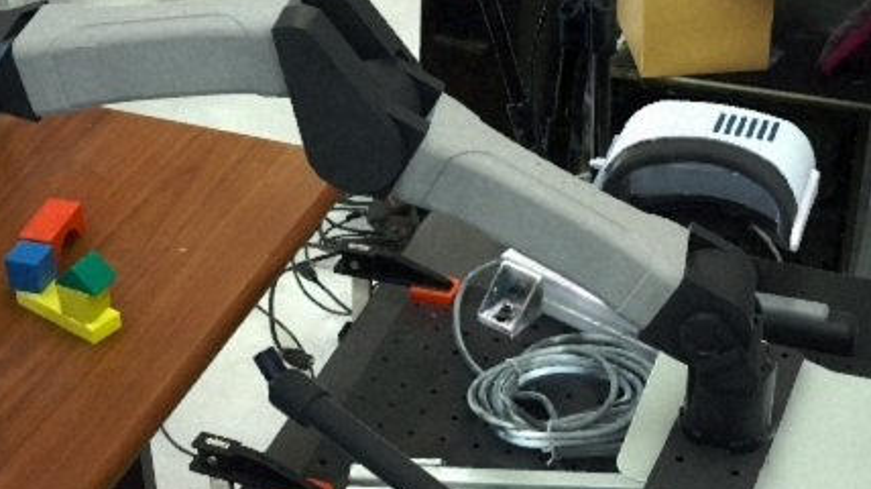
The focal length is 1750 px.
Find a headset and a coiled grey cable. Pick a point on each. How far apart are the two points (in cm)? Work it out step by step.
Headset: at (666, 166), depth ≈ 145.6 cm
Coiled grey cable: at (583, 353), depth ≈ 135.5 cm
Difference in the image plane ≈ 16.5 cm
Depth difference = 145.6 − 135.5 = 10.1 cm
Distance = √(difference in the image plane² + depth difference²) = √(16.5² + 10.1²) = 19.3 cm
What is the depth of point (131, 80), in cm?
112.0
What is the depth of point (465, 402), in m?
1.346
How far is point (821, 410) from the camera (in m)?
1.281
